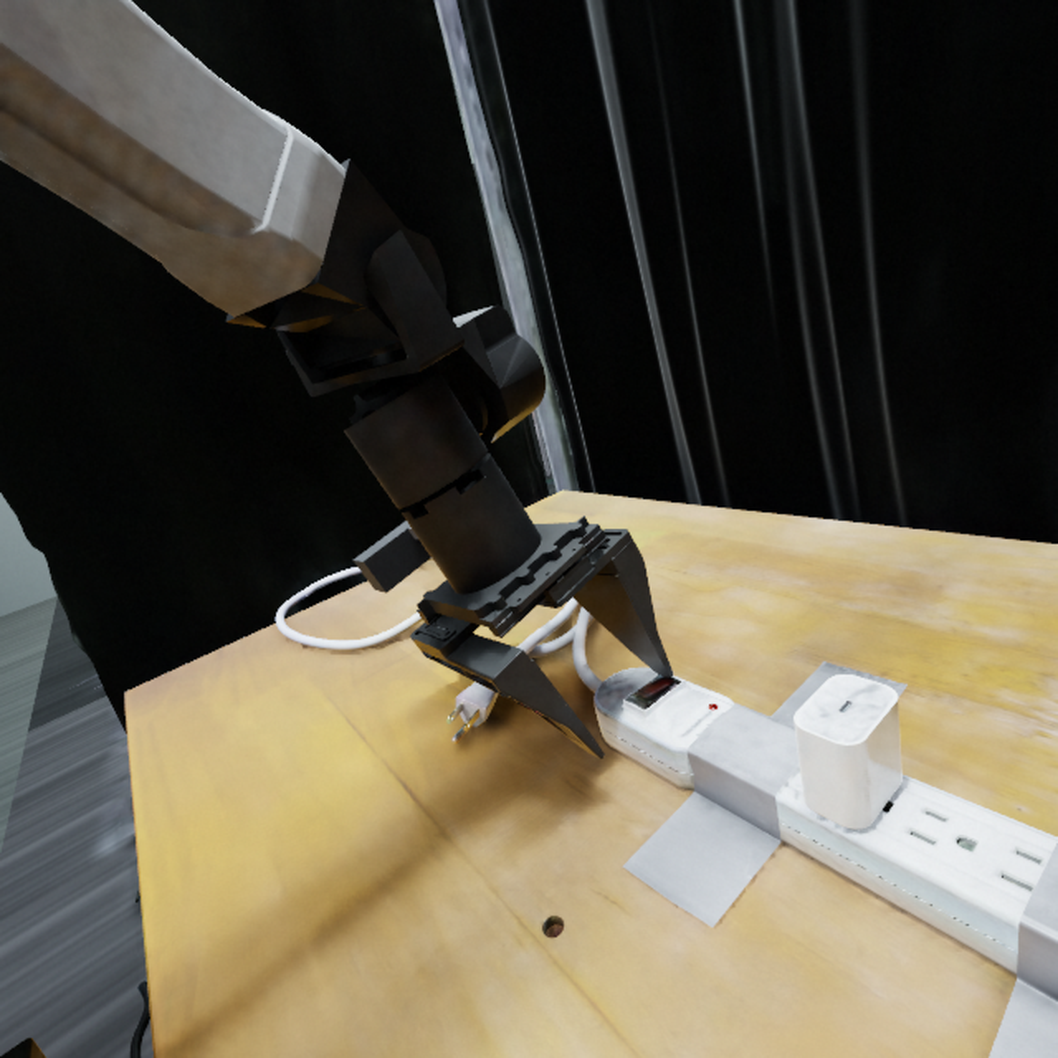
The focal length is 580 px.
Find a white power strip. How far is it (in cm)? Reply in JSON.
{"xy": [962, 891], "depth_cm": 20.0}
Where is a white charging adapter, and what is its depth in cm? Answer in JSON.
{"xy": [855, 784], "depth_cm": 22.0}
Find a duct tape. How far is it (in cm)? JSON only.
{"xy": [757, 754], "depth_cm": 27.5}
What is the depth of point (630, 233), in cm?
74.2
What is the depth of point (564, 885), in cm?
26.9
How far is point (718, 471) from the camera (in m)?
0.706
